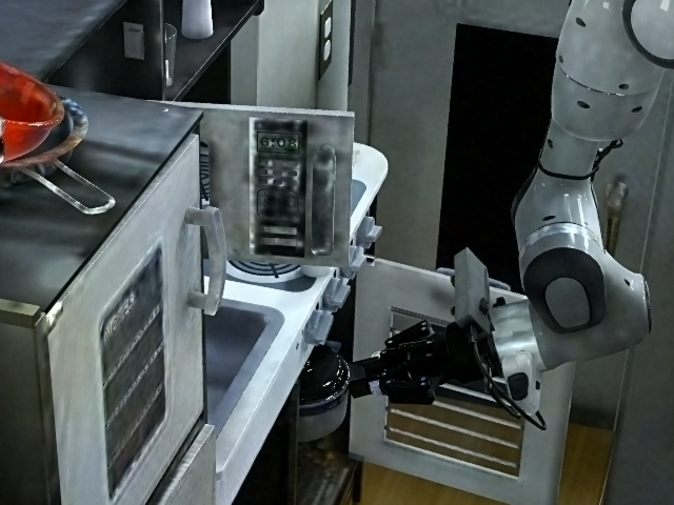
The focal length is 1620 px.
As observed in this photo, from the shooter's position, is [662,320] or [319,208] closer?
[319,208]

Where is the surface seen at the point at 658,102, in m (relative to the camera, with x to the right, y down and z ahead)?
(0.442, -0.206, 2.215)

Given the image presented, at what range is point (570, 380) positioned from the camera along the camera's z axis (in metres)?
1.97

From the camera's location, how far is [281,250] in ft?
4.55

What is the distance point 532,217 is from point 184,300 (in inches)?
23.45

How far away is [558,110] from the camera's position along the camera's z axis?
1.64 m

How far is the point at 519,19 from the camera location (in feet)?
7.25

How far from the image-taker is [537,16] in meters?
2.20

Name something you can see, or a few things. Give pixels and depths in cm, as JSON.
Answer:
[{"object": "fridge door", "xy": [187, 477], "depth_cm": 138.4}, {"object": "white shaker", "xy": [192, 13], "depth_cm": 176.5}, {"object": "pot", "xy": [311, 426], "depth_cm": 185.3}, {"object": "stove knob", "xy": [333, 301], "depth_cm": 181.7}]

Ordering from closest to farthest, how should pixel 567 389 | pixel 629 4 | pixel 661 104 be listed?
pixel 629 4 < pixel 567 389 < pixel 661 104

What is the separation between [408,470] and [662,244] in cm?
51.4

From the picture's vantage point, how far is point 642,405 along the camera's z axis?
8.133 ft

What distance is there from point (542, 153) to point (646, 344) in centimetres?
71.3

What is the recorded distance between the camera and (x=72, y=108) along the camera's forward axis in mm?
1229

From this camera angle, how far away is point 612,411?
8.203ft

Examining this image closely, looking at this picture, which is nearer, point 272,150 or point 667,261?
point 272,150

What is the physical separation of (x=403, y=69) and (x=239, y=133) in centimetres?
99.8

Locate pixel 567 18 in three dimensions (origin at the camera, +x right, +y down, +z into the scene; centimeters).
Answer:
(22.7, -23.2, 159.4)
